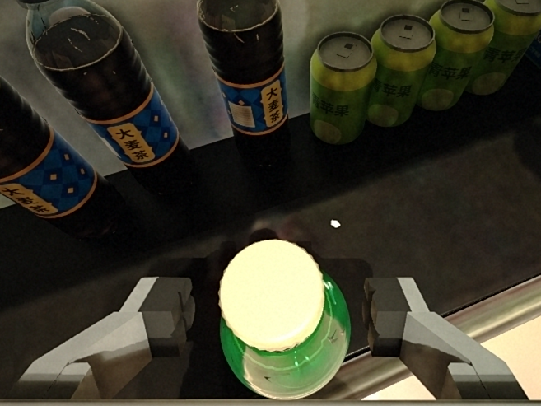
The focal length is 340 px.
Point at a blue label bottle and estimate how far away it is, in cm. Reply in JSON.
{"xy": [118, 77], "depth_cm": 23.6}
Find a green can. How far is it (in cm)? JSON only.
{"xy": [342, 75], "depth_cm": 31.3}
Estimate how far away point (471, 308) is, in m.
0.313
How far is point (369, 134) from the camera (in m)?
0.415
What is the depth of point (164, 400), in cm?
6.2
